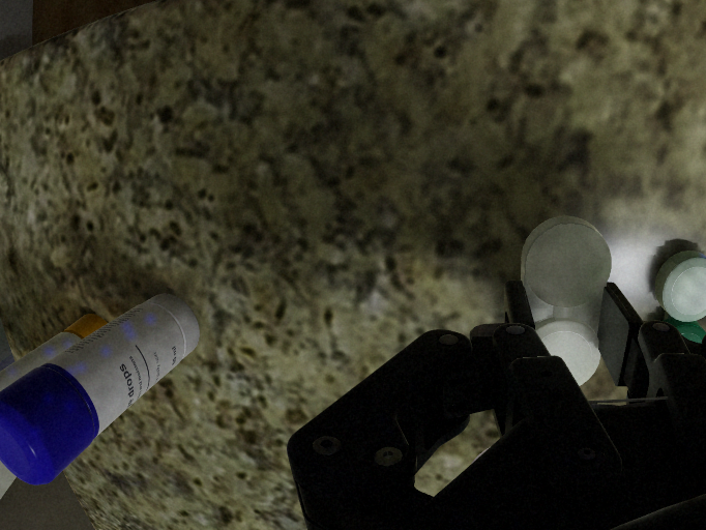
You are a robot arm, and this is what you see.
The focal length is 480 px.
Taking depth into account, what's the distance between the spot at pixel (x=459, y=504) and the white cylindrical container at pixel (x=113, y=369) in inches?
Approximately 6.1 in.
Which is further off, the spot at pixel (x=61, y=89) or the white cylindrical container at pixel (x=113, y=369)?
The spot at pixel (x=61, y=89) is further away.
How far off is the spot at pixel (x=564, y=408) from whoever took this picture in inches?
It's 3.1 in away.
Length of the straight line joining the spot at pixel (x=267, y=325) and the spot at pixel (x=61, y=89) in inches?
roughly 6.6 in
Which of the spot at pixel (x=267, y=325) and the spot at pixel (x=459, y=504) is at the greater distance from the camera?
Looks like the spot at pixel (x=267, y=325).
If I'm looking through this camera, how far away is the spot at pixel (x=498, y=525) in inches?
Roughly 2.5 in from the viewpoint.
